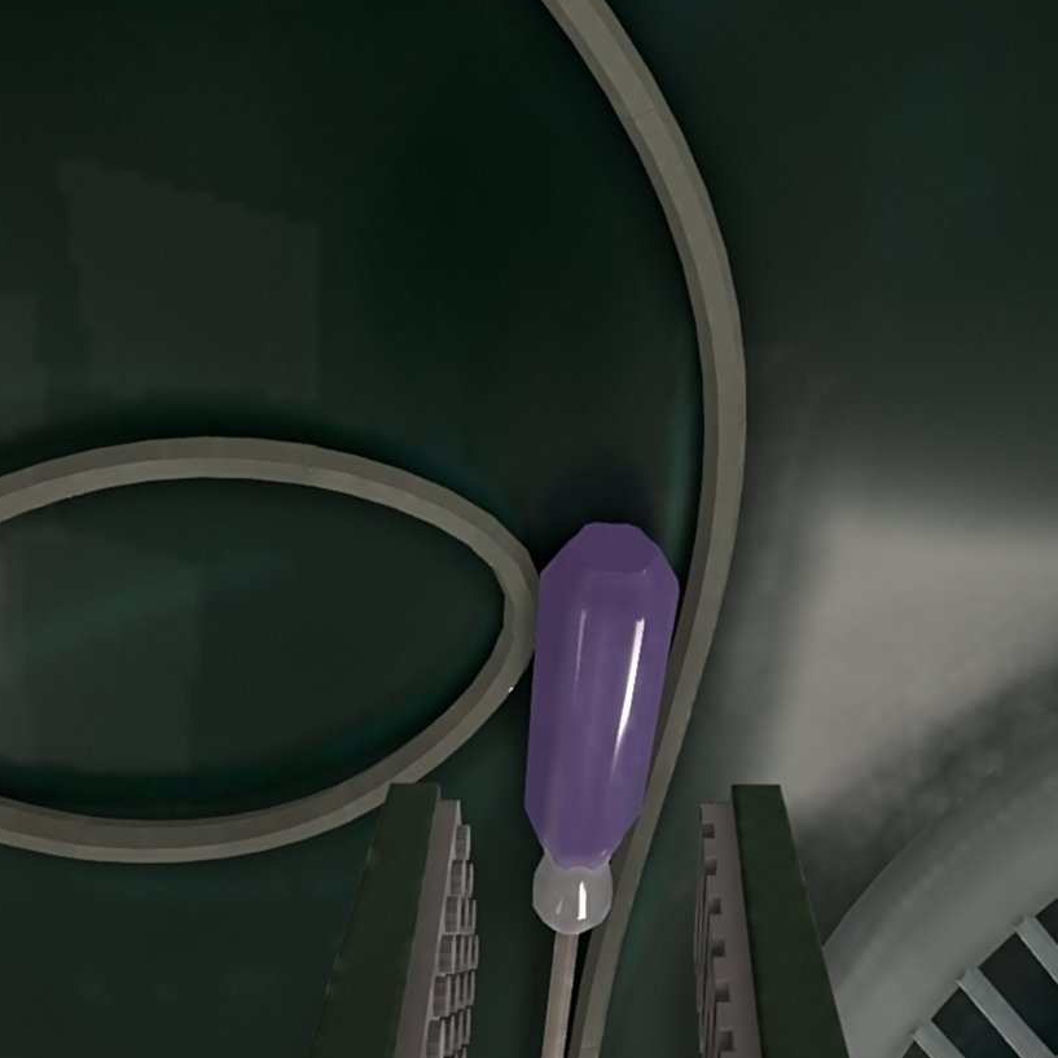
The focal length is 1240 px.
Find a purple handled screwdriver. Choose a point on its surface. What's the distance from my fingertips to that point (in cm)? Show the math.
Where the fingertips would meet: at (585, 895), depth ≈ 12.2 cm
Purple handled screwdriver: at (578, 676), depth ≈ 14.2 cm
Ahead = object depth - fingertip depth = 14.2 - 12.2 = 2.0 cm
Right of the fingertips ≈ -0.1 cm
Down from the fingertips ≈ -1.7 cm
Distance = sqrt(ahead^2 + right^2 + down^2) = sqrt(2.0^2 + (-0.1)^2 + (-1.7)^2) = 2.6 cm
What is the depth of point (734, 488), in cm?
14.3
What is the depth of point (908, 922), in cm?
15.1
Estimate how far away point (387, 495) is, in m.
0.141
